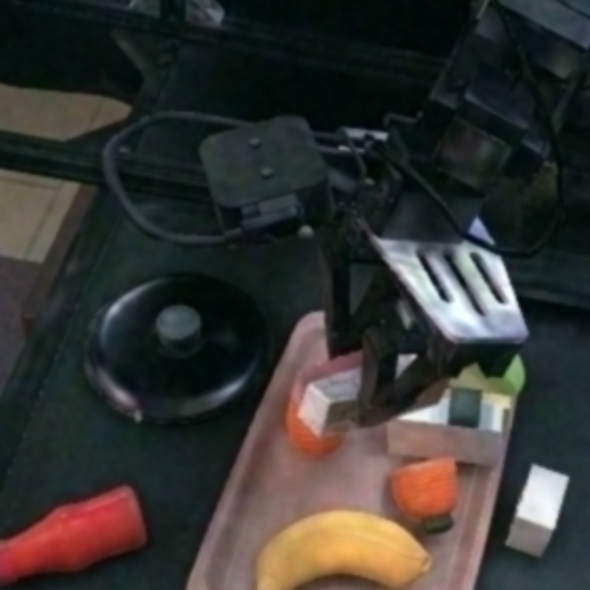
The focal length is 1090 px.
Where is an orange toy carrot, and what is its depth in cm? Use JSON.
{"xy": [437, 487], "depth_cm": 61.5}
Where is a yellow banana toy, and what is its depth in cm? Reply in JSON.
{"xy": [392, 548], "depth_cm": 58.7}
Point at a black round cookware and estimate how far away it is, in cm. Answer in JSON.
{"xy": [182, 329], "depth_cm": 66.3}
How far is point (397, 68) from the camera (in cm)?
88.1
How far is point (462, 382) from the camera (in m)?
0.671
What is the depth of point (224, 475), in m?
0.638
